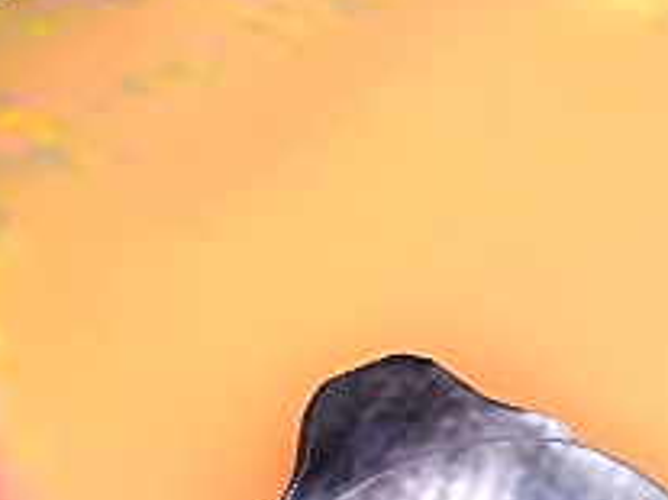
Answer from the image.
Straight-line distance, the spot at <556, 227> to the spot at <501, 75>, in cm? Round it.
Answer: 3
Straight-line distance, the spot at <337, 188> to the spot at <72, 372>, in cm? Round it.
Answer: 5
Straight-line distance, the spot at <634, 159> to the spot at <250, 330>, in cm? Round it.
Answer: 7
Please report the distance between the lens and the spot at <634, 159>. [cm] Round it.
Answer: 27
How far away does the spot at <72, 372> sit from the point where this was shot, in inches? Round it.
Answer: 10
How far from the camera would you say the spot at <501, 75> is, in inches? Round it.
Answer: 11
